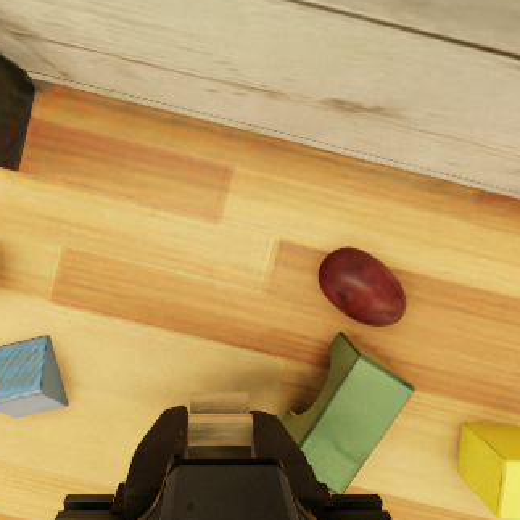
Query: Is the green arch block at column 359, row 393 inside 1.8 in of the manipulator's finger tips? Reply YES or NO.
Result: NO.
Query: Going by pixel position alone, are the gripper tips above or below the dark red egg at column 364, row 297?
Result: Below.
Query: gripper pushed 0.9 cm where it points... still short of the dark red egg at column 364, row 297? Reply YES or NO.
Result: YES.
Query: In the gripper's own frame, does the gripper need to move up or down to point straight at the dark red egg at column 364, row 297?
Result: up
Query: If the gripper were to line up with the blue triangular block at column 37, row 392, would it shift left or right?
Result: left
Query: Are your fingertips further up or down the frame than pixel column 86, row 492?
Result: Up.
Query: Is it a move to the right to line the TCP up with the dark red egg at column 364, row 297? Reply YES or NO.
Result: YES.
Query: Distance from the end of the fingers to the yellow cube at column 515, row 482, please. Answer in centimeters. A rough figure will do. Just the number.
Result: 13
